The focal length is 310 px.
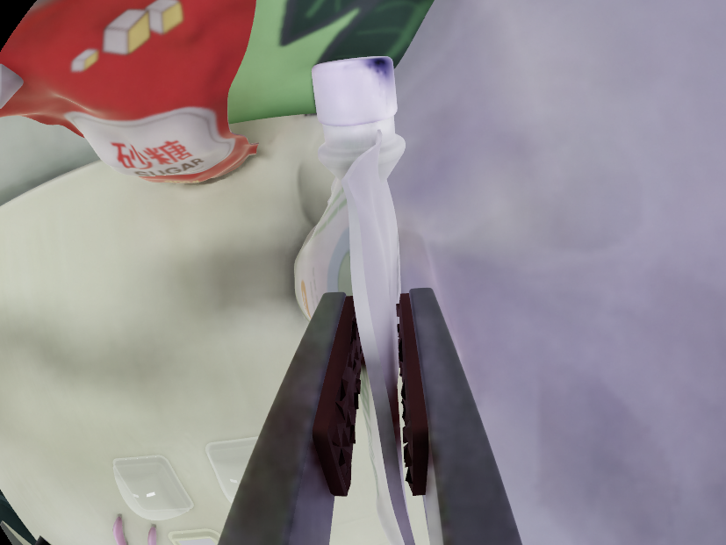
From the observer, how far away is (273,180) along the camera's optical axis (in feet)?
0.77

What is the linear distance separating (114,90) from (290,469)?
0.13 meters

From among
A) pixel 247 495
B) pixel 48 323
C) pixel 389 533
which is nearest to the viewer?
pixel 247 495

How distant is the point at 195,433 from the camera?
22.6 centimetres

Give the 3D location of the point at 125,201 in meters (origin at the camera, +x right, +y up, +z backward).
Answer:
(-0.195, 0.060, -0.204)

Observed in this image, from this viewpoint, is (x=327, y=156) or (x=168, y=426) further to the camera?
(x=168, y=426)

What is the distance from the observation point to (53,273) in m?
0.19

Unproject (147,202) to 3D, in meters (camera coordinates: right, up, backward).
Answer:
(-0.174, 0.058, -0.209)

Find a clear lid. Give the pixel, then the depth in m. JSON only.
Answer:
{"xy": [149, 478], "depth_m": 0.193}

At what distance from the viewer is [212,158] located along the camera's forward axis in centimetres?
16.1

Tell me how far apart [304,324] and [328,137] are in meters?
0.19

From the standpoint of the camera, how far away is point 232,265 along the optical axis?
0.23m

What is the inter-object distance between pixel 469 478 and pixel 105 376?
30.7 cm

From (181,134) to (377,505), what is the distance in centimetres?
15.5

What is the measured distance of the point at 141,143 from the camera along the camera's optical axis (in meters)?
0.11

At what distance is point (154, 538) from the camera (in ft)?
0.64

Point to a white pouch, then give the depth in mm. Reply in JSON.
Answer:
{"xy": [330, 253], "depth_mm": 155}

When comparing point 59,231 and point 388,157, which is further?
point 59,231

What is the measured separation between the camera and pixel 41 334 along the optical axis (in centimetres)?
18.3
